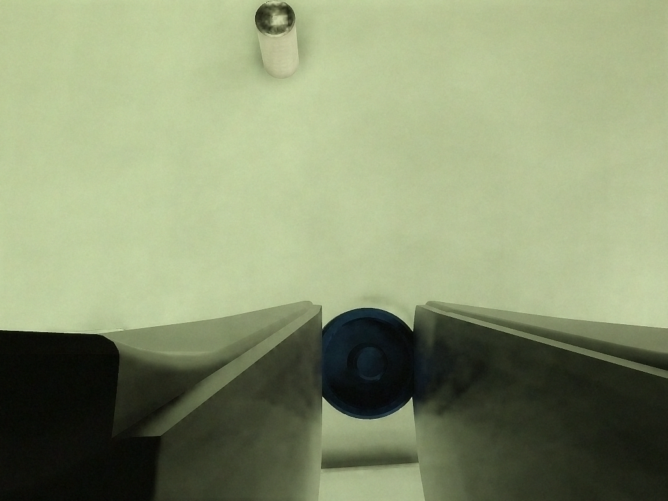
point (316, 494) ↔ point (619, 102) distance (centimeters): 11.9
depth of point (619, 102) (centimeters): 16.4
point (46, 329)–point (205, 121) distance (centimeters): 5.3
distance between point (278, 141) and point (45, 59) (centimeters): 5.3
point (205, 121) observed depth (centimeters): 16.3
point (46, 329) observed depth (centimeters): 15.3
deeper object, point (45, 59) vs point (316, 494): point (45, 59)
